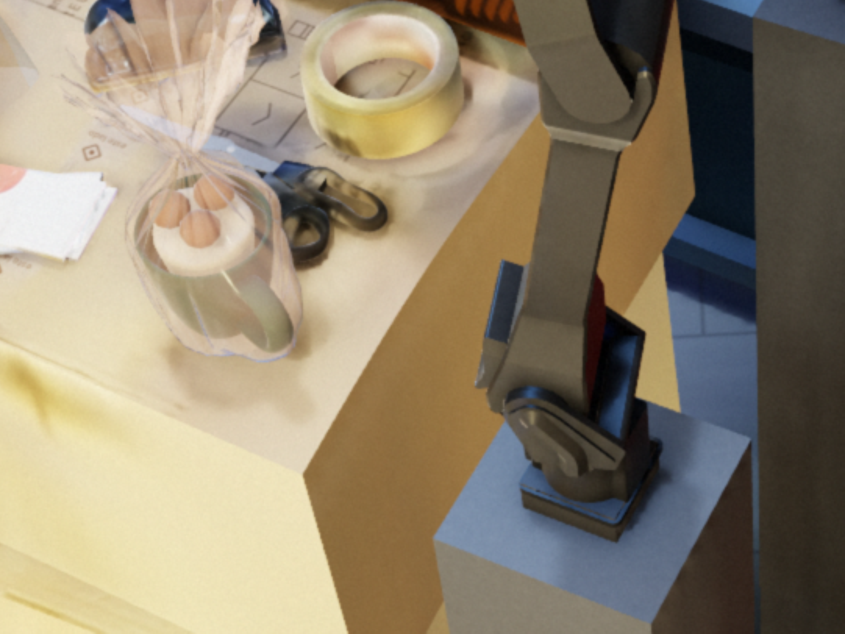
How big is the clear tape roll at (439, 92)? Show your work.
Actual span ~ 10.3 cm
Opposite edges: (304, 92), (460, 66)
Span in the image = sqrt((460 - 304)**2 + (92 - 66)**2) = 158 px
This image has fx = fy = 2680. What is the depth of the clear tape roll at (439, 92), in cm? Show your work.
Depth = focal length * actual span / span in the image = 2680 * 10.3 / 158 = 174.7 cm
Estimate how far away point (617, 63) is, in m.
1.243
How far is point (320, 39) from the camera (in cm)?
177.2
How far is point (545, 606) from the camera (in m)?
1.555
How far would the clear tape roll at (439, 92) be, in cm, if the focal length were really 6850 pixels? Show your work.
Depth = focal length * actual span / span in the image = 6850 * 10.3 / 158 = 446.6 cm
